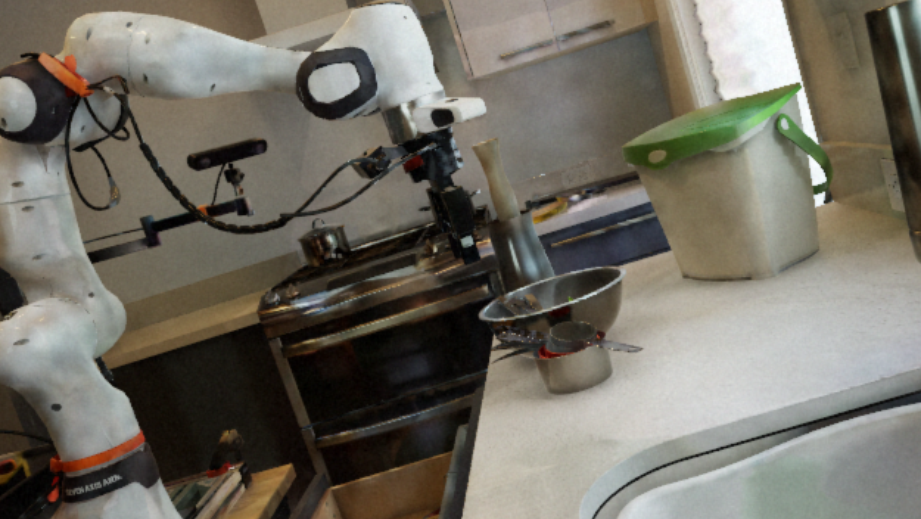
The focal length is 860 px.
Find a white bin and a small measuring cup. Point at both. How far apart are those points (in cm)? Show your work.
White bin: at (706, 192), depth ≈ 116.7 cm
Small measuring cup: at (585, 336), depth ≈ 98.9 cm
Gap in the image plane ≈ 25.1 cm
Depth gap = 116.7 - 98.9 = 17.8 cm
Distance = √(gap in the image plane² + depth gap²) = √(25.1² + 17.8²) = 30.8 cm
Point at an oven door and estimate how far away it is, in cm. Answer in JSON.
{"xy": [354, 372], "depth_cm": 265.0}
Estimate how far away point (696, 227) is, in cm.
121.1
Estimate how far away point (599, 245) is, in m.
2.67
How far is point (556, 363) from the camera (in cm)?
93.6
